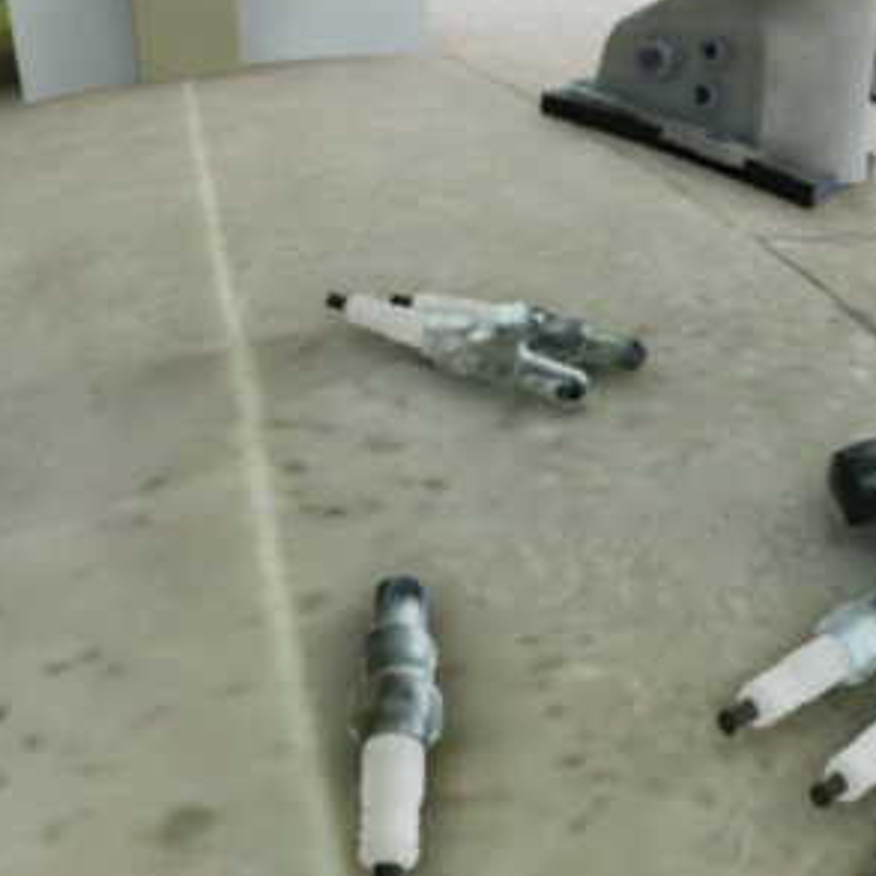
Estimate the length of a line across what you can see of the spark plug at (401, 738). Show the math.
Real span ≈ 1.6 cm
Edges: (352, 738), (439, 738)
Apparent span = 439 − 352 = 87 px
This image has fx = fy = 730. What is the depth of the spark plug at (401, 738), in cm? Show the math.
Distance from the camera = focal length × real span / apparent span = 730 × 1.6 / 87 = 13.4 cm
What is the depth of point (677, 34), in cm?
37.5
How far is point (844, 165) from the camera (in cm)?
36.1
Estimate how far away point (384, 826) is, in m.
0.11
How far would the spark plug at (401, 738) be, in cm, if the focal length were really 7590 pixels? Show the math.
Distance from the camera = focal length × real span / apparent span = 7590 × 1.6 / 87 = 139.6 cm
